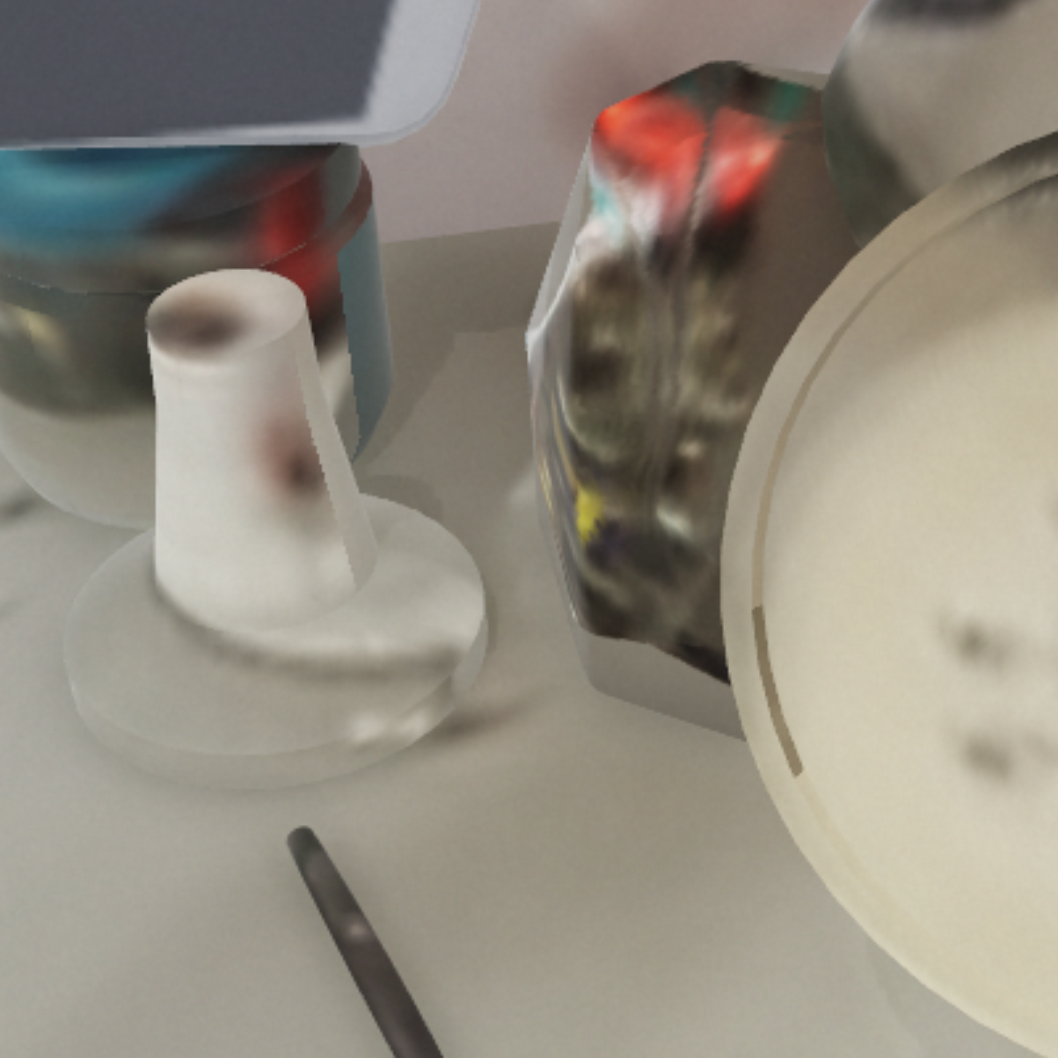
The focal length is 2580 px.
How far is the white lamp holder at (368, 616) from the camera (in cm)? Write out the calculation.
Actual size ≈ 7.7 cm
Edge pixels: (156, 509), (485, 596)
Apparent size = sqrt((485 - 156)^2 + (596 - 509)^2) = 340 px
Distance from the camera = focal length * actual size / apparent size = 2580 * 7.7 / 340 = 58.4 cm
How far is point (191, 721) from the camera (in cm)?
53.8
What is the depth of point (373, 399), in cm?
62.6
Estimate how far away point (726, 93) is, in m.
0.559
